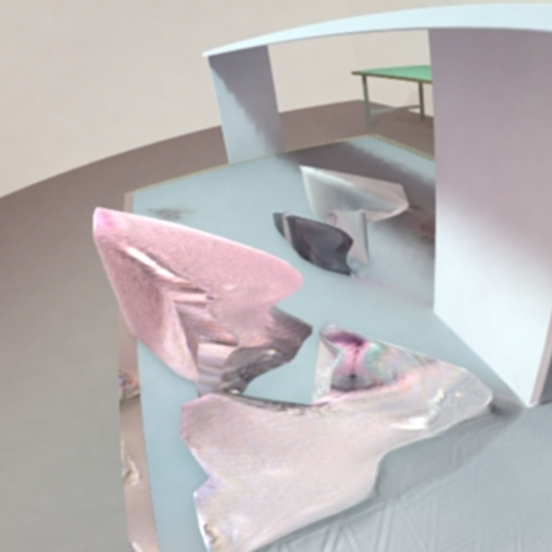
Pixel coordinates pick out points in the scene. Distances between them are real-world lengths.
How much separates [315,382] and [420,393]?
16.7 centimetres

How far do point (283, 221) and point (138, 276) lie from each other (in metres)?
0.448

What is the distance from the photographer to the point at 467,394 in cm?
46.0

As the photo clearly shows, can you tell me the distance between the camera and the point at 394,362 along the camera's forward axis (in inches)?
20.64

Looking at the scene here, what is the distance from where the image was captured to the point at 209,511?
39.5cm

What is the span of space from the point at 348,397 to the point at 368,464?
89 mm

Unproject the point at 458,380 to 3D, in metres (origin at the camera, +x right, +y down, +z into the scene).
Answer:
(0.206, 0.114, 0.476)

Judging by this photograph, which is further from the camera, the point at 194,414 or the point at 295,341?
the point at 295,341

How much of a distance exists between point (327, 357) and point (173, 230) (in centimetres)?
28.9

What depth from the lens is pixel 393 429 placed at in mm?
426

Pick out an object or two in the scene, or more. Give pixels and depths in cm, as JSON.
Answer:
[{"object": "pale pink plastic bag", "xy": [299, 479], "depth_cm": 40.9}]

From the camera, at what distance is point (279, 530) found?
38.5cm

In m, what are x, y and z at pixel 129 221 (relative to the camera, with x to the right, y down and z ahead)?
(-0.238, -0.093, 0.719)

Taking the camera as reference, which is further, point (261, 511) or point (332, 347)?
point (332, 347)

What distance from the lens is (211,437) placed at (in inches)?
19.03

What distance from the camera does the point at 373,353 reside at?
1.796ft

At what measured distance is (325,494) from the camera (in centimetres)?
39.4

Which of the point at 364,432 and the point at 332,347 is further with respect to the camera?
the point at 332,347
